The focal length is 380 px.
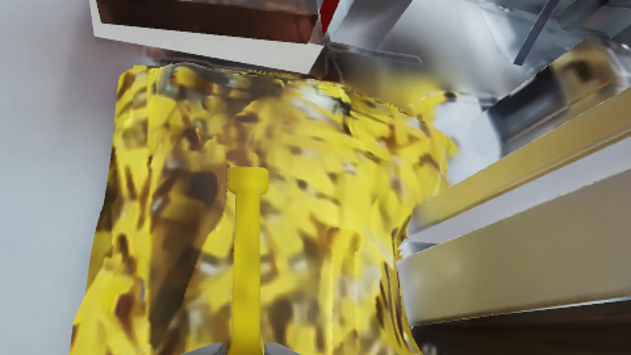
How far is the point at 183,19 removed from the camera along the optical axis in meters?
0.146

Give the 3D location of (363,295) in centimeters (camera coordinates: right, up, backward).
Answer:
(1.5, -4.0, -13.0)

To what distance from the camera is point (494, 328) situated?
0.437ft

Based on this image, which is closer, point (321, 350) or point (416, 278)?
point (321, 350)

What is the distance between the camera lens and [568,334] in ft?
0.391

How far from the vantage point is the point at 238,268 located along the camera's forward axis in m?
0.085

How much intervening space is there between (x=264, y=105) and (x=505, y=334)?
121 mm

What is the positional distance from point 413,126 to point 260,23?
0.090m

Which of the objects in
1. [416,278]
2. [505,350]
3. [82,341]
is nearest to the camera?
[82,341]

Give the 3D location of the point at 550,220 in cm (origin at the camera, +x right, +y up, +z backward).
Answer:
(6.0, -1.1, -11.0)

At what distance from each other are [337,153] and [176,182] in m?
0.069

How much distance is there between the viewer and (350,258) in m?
0.136

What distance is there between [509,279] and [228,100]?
0.119m

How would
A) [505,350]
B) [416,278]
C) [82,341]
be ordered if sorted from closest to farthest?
1. [82,341]
2. [505,350]
3. [416,278]

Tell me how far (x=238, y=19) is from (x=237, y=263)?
0.352 feet

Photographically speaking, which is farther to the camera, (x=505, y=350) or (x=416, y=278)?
(x=416, y=278)

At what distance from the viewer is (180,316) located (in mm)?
105

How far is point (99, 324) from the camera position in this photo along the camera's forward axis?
4.20 inches

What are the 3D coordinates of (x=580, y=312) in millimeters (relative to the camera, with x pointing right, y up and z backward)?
(73, -39, -119)

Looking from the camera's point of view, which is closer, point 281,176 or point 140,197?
point 140,197

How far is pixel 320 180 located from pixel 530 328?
0.082 m

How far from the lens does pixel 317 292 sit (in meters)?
0.124

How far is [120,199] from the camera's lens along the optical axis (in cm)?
12.7
